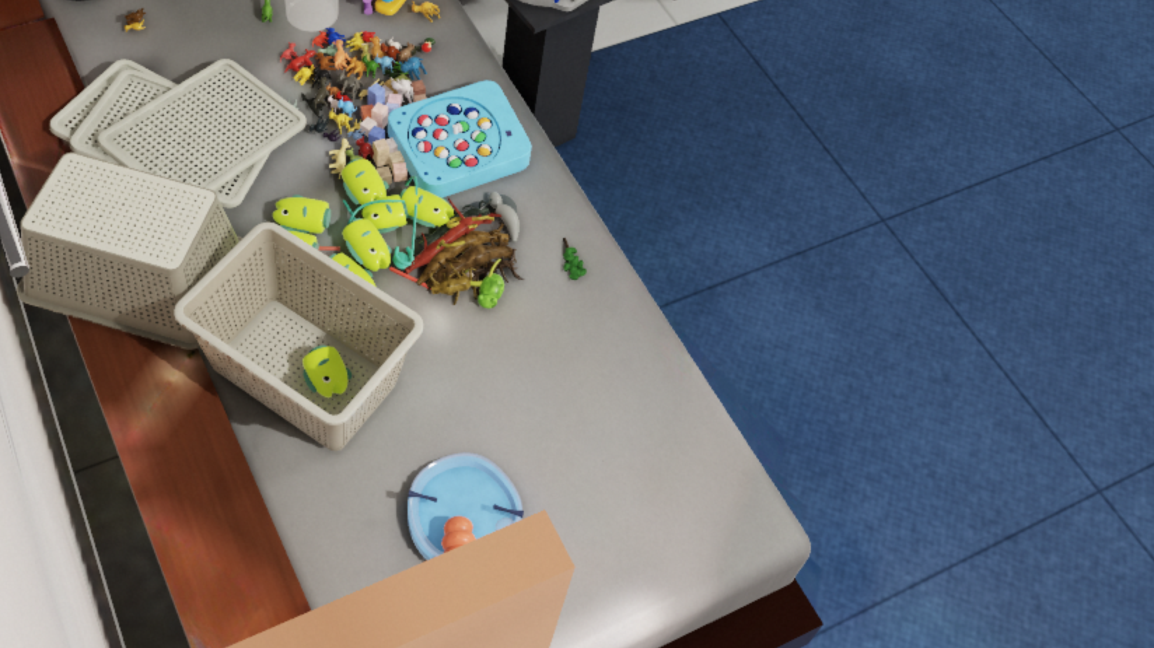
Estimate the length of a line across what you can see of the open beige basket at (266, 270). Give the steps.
Actual size ~ 27.2 cm
Edges: (211, 269), (389, 392)
Size in the image = sqrt((389 - 211)**2 + (392 - 269)**2) = 216 px
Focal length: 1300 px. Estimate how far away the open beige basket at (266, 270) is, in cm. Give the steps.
Depth = focal length * actual size / size in the image = 1300 * 27.2 / 216 = 163.7 cm
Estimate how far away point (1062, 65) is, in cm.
277.3
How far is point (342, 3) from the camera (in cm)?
213.3
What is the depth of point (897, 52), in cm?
276.2
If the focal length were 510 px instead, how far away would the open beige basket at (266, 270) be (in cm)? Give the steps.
Depth = focal length * actual size / size in the image = 510 * 27.2 / 216 = 64.2 cm
